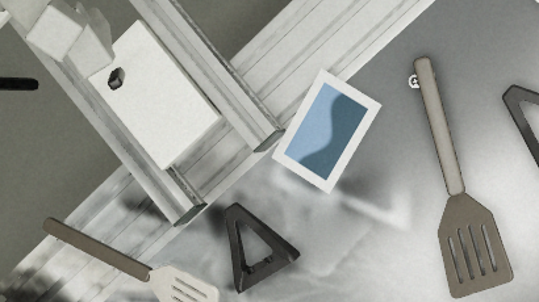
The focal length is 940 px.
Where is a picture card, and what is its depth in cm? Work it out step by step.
Position in the image: (317, 149)
Opposite edges: (299, 175), (351, 86)
Span in pixels = √((351 − 299)² + (175 − 86)²) = 103 px
Real span ≈ 9.4 cm
Distance = focal length × real span ÷ span in pixels = 940 × 9.4 ÷ 103 = 85.8 cm
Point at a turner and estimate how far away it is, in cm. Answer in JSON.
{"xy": [164, 294], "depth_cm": 91.4}
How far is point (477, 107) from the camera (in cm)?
82.4
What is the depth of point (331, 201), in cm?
87.0
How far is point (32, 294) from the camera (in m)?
0.972
